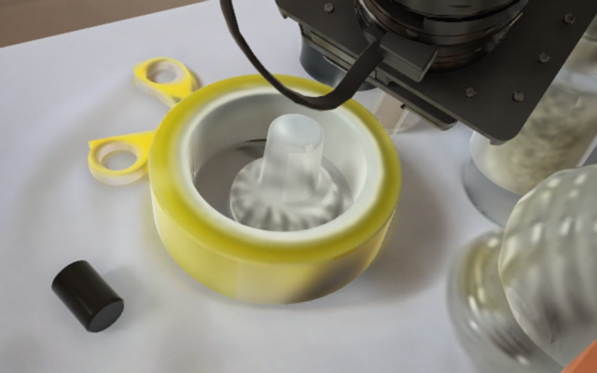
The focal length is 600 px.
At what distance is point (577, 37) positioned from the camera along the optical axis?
0.680ft

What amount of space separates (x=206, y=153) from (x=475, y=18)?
6.86 inches

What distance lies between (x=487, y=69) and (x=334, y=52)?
0.190 ft

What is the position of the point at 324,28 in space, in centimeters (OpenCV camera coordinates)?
(0.9, -5.8, 21.8)

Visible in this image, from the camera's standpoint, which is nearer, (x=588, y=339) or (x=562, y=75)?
(x=588, y=339)

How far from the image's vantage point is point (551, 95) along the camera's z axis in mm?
270

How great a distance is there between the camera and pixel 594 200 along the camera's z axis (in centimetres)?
22.0

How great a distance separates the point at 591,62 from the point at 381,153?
0.333 ft

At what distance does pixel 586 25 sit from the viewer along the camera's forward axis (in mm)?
207

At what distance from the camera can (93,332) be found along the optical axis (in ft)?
0.78

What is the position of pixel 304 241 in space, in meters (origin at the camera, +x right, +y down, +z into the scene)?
(0.002, 0.023, 0.245)

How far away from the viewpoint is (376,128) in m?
0.29

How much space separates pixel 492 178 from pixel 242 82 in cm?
14.1

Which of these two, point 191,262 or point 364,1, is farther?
point 191,262

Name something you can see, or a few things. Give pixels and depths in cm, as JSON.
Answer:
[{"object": "black cap", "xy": [87, 286], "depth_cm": 23.7}, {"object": "yellow tape roll", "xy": [357, 132], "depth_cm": 28.7}, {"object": "yellow ring handle", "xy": [107, 176], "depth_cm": 29.0}]

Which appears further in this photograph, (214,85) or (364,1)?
(214,85)

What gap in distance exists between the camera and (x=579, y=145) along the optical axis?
287mm

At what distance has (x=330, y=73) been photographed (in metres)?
0.35
